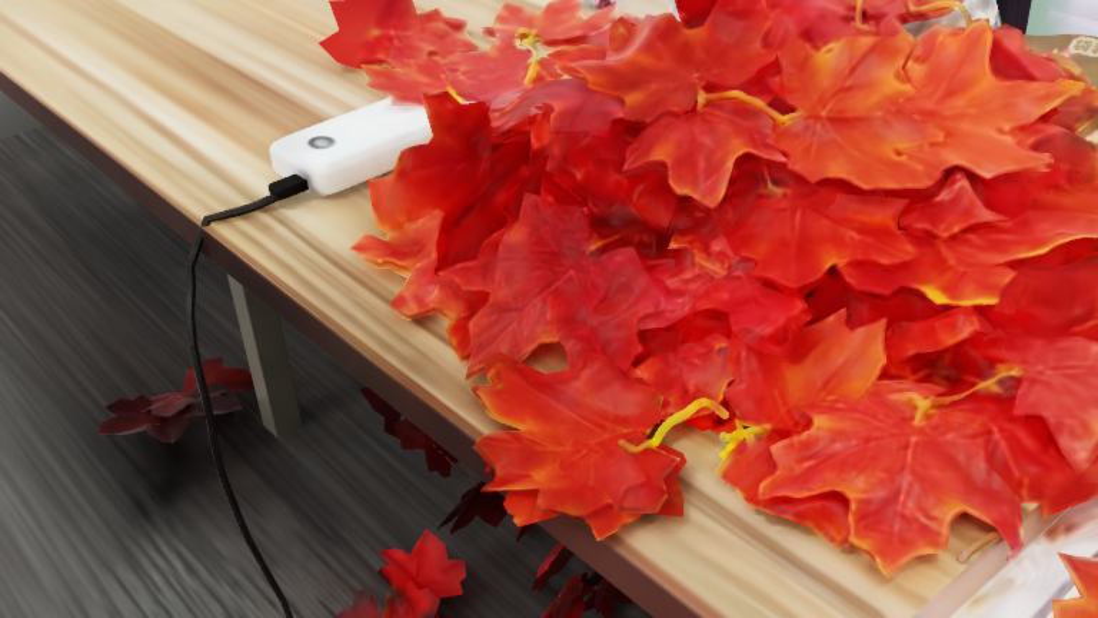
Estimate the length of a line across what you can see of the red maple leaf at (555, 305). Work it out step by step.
Physical size ~ 9.1 cm
Opposite edges: (494, 281), (638, 339)
Size in the image = sqrt((638 - 494)**2 + (339 - 281)**2) = 155 px
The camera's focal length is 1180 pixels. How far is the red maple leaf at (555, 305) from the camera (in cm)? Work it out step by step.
Distance from the camera = focal length * physical size / size in the image = 1180 * 9.1 / 155 = 69.3 cm
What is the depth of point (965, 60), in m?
0.708
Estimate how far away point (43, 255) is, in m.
2.285
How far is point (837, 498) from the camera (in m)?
0.536
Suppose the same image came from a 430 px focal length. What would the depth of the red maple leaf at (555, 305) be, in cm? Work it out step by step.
Distance from the camera = focal length * physical size / size in the image = 430 * 9.1 / 155 = 25.2 cm
